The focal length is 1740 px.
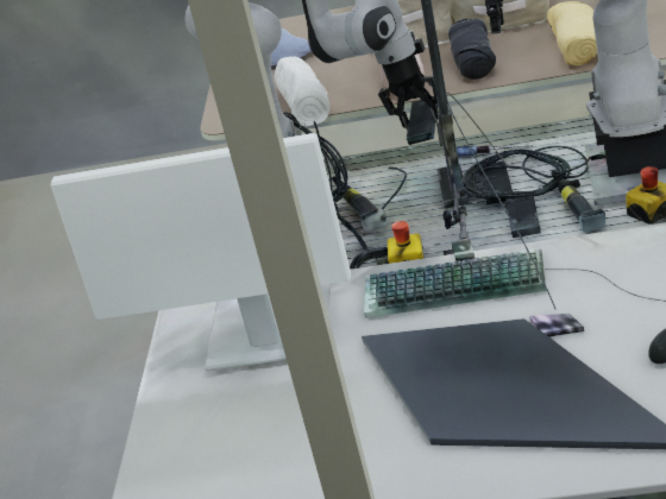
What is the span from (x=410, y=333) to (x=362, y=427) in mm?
268

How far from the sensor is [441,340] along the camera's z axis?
3.299 m

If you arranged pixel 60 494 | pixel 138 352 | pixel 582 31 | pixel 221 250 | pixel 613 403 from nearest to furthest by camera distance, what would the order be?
pixel 613 403, pixel 221 250, pixel 582 31, pixel 60 494, pixel 138 352

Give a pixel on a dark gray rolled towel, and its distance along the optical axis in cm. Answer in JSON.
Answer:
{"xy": [467, 58], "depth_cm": 400.9}

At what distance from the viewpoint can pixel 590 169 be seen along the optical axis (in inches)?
151.10

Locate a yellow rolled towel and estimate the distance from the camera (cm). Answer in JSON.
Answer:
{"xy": [564, 19], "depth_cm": 405.0}

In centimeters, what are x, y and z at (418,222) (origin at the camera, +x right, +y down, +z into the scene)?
(18.7, -5.9, 383.8)

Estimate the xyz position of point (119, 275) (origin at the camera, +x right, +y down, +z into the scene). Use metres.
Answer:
(-0.402, 0.048, 3.284)

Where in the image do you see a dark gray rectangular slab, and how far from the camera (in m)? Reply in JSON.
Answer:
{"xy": [443, 390], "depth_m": 3.165}

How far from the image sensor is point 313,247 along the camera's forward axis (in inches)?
127.28

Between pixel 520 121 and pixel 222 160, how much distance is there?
2719mm

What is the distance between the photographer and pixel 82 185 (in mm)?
3184

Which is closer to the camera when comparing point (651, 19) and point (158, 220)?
point (158, 220)

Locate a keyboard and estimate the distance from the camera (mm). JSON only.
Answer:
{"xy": [434, 283], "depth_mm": 3472}

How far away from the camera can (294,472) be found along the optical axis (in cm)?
307.9

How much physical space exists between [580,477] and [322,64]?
1.664 metres

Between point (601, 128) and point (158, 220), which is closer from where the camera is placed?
point (158, 220)

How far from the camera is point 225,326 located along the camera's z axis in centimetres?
349.5

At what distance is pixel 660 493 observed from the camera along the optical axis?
10.953 feet

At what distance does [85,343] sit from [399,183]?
58.83 inches

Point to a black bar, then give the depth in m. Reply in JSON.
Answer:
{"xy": [422, 130], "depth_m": 3.832}

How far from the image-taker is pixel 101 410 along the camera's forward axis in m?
4.821
